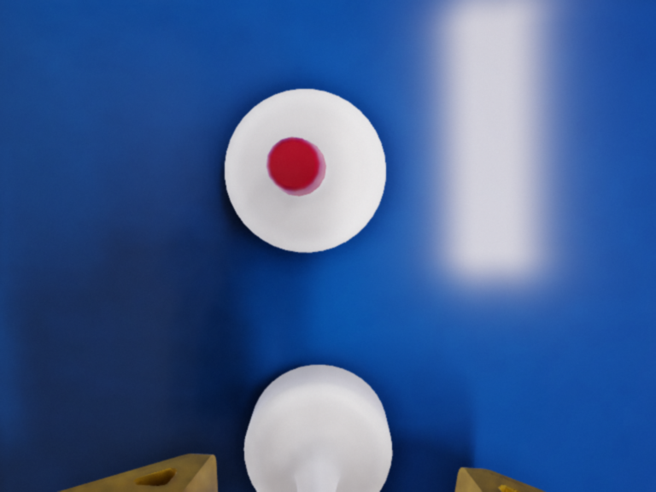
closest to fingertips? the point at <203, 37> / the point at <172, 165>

point at <172, 165>

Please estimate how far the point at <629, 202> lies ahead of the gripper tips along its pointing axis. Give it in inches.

1.2

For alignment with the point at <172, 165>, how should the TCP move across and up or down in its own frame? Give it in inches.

1.4 to the left, then 2.3 up

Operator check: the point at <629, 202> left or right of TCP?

right

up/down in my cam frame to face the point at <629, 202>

up

